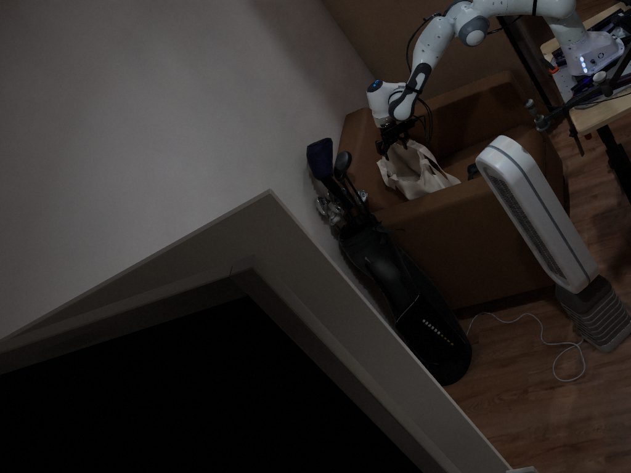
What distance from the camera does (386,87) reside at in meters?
3.457

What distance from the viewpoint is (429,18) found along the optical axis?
3.332m

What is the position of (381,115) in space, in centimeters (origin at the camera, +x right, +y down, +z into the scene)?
(26.0, -48.1, 351.4)

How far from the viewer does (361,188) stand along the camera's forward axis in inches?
146.30

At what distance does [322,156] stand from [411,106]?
0.410 metres

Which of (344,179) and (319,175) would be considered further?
(344,179)

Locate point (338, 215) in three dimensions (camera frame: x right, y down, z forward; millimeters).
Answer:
(93, -83, 3582)

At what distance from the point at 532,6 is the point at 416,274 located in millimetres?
1176

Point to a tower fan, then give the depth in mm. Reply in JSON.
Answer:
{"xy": [609, 315], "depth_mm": 3373}

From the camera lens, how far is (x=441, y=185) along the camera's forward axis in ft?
12.481

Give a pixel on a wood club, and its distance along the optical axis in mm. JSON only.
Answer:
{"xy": [342, 166], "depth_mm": 3525}

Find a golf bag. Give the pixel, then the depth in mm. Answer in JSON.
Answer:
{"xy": [389, 270], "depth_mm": 3635}

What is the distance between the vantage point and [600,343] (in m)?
3.443

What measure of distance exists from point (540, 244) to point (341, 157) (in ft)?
2.818

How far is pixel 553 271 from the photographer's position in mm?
3339

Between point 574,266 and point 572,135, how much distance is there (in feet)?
1.795

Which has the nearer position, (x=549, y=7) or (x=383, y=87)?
(x=549, y=7)

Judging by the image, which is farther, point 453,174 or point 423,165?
point 453,174

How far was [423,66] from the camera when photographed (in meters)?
3.306

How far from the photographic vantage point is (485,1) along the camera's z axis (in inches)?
125.68
